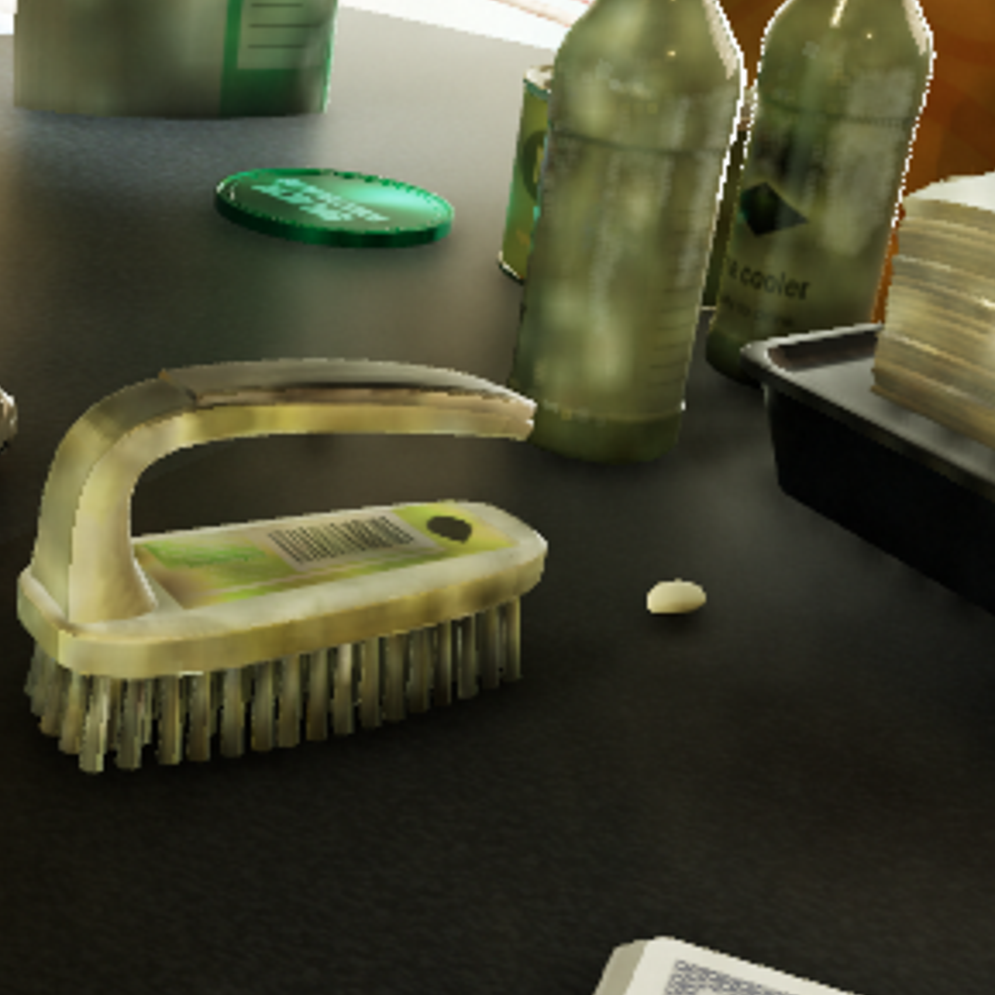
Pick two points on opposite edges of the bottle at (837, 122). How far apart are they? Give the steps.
Physical span ≈ 4.4 cm
Edges: (754, 106), (911, 137)
Apparent span = √((911 - 754)² + (137 - 106)²) = 160 px
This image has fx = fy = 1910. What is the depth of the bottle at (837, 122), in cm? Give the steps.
Distance from the camera = focal length · physical span / apparent span = 1910 · 4.4 / 160 = 52.5 cm
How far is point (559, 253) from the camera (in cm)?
47.8
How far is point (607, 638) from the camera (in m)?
0.404
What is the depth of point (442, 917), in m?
0.306
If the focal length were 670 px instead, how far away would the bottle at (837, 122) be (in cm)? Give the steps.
Distance from the camera = focal length · physical span / apparent span = 670 · 4.4 / 160 = 18.4 cm
